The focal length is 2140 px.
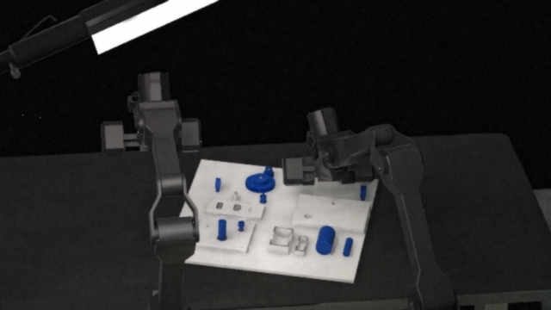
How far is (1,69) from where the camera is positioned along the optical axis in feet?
12.174

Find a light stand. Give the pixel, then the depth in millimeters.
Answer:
(113, 27), 3725 millimeters

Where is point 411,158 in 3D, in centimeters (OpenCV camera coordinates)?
(25.3, 0.6, 397.6)

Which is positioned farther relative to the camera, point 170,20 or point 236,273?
point 236,273

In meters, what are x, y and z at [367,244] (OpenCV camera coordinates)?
(0.186, 0.182, 4.340)

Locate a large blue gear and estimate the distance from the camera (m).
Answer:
(256,183), 4.489 m

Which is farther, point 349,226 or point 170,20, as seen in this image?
point 349,226

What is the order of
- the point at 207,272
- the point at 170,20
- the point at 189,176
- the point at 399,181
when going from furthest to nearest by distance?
1. the point at 189,176
2. the point at 207,272
3. the point at 399,181
4. the point at 170,20

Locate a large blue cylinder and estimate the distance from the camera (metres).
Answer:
[325, 246], 4.282 metres

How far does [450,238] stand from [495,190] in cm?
21.7

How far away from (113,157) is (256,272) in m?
0.526

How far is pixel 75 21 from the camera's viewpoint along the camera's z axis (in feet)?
12.218

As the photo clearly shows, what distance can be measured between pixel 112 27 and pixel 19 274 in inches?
27.80

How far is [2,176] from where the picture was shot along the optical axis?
451.9 centimetres

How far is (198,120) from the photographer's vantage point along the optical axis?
402.6 centimetres

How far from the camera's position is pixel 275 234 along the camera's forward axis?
4.330m

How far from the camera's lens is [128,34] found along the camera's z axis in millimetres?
3715

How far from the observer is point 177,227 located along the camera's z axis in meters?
3.673

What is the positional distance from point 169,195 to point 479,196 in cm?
101.6

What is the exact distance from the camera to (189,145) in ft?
13.168
